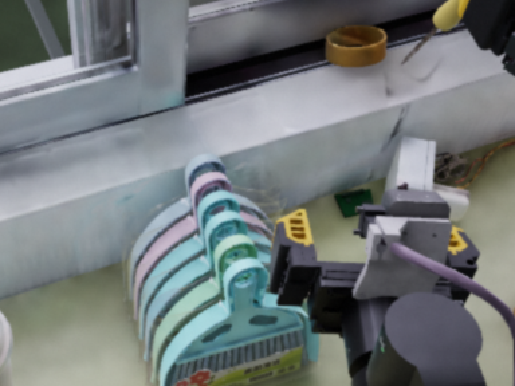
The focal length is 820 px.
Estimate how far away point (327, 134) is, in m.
0.897
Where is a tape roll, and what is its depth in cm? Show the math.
Position in the image: (370, 52)
Endpoints: (326, 46), (385, 46)
Apparent size = 385 − 326 = 59 px
Physical size ≈ 6.6 cm
Depth = focal length × physical size / apparent size = 820 × 6.6 / 59 = 91.7 cm
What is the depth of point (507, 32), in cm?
69.4
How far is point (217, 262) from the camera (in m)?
0.717
